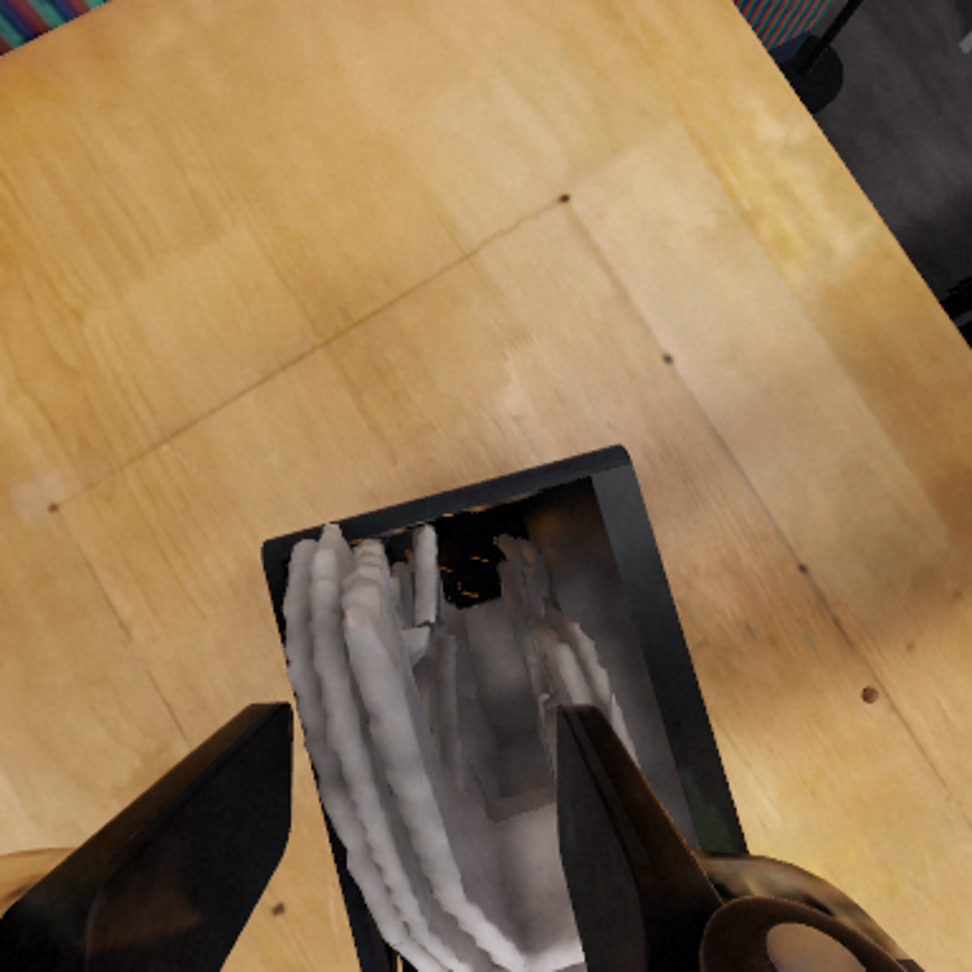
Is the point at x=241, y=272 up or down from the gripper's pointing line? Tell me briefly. Move the gripper up.
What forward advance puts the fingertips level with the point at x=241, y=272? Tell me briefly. Still 153 millimeters.
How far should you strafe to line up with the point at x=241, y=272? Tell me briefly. Best guess: 113 millimeters left.
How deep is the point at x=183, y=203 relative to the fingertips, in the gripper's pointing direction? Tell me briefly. 152 millimeters from the fingertips.
